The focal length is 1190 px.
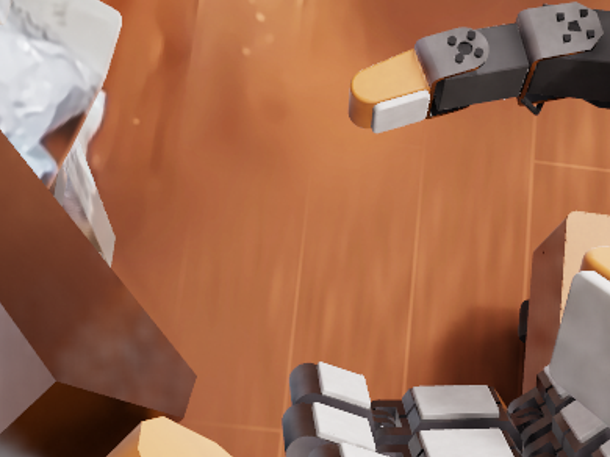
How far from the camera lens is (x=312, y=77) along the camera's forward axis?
1627 millimetres

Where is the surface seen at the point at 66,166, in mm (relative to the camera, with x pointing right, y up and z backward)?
(-226, 59, -1143)

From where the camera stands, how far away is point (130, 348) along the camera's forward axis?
78 mm

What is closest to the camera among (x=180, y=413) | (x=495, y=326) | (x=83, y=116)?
(x=180, y=413)

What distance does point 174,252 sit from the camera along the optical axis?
1551 mm

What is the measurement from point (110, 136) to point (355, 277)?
0.375 m

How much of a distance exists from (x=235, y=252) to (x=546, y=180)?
43.5 cm

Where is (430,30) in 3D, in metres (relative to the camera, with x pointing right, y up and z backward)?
(0.176, 0.277, -1.656)

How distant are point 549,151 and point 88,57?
869 millimetres

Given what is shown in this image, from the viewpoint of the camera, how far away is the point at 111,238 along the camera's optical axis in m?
1.518

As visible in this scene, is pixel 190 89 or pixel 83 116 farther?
pixel 190 89

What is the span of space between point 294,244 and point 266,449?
0.881ft

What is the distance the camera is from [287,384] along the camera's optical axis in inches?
59.57

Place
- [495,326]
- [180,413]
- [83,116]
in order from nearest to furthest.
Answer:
[180,413], [83,116], [495,326]

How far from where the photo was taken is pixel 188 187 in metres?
1.576

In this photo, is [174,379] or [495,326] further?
[495,326]

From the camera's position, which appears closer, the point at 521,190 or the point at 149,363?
the point at 149,363

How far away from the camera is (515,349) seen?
5.057 feet

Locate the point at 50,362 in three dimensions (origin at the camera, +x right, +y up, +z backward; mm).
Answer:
(-13, -7, -62)

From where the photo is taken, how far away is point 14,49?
847mm

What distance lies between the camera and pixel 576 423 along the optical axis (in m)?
0.449

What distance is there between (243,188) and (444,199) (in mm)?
271

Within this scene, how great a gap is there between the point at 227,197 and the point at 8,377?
1516mm
